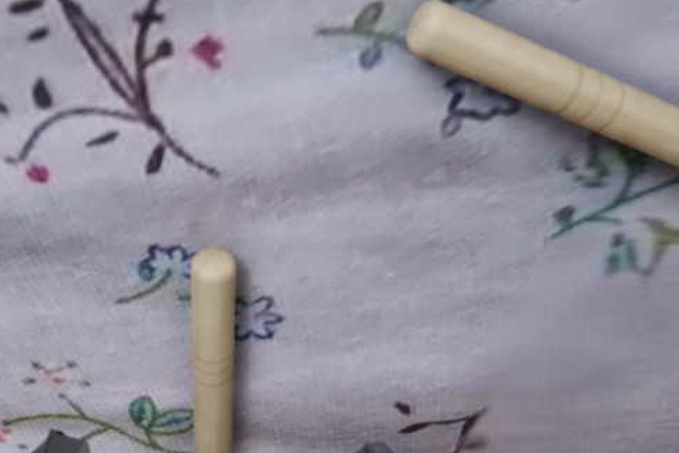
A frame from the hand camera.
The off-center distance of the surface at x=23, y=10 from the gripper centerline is 0.7 inches to the left.
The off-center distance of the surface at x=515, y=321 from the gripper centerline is 1.6 inches to the right.
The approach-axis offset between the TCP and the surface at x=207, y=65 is 0.6 inches.
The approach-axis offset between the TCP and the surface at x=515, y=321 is 0.6 inches.
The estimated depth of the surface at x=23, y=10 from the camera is 4.3 inches.
